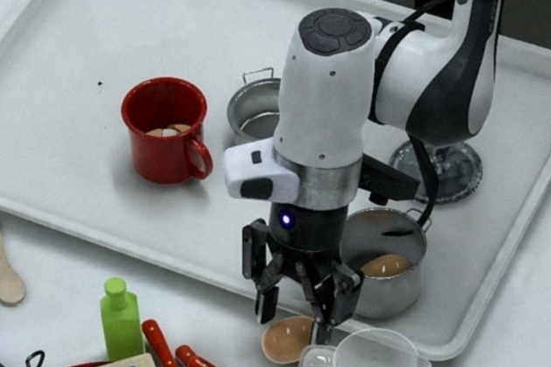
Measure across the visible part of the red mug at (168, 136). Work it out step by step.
Actual span ~ 11.6 cm
Opposite edges: (158, 77), (176, 184)
Span in pixels = sqrt((176 - 158)**2 + (184 - 77)**2) = 109 px
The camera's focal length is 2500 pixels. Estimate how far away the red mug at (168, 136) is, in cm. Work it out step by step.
Depth = focal length * actual span / span in pixels = 2500 * 11.6 / 109 = 266.1 cm
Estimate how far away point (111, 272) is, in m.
2.619
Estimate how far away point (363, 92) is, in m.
2.331
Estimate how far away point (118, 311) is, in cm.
246.7
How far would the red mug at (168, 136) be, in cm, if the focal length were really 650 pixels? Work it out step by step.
Depth = focal length * actual span / span in pixels = 650 * 11.6 / 109 = 69.2 cm
